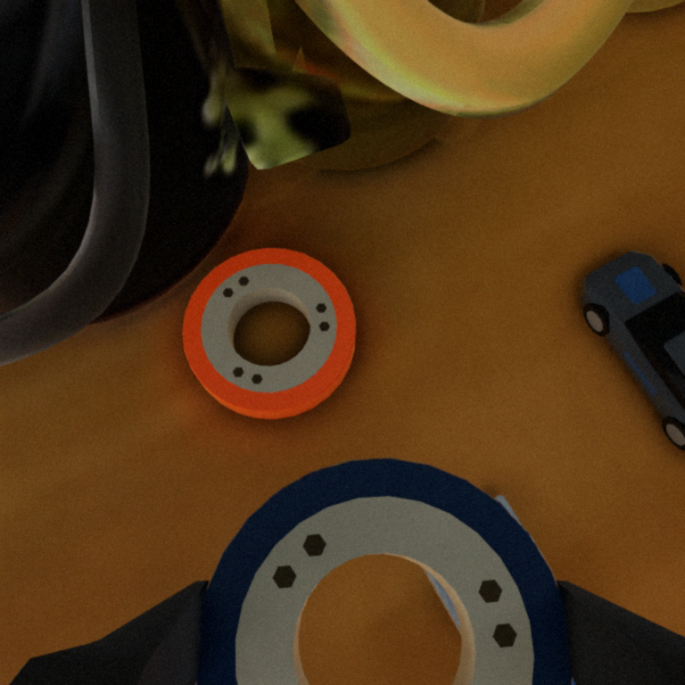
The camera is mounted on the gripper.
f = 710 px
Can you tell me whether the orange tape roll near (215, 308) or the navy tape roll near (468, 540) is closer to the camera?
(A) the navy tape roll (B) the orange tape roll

(A)

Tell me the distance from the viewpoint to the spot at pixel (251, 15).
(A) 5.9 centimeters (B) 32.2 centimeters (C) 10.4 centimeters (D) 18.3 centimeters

(D)

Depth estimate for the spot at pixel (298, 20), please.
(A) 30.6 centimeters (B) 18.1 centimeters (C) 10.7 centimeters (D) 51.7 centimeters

(B)

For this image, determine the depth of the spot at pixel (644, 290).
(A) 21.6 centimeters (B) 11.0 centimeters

(A)

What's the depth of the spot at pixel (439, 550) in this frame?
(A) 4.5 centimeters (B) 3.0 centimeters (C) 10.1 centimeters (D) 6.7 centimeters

(C)

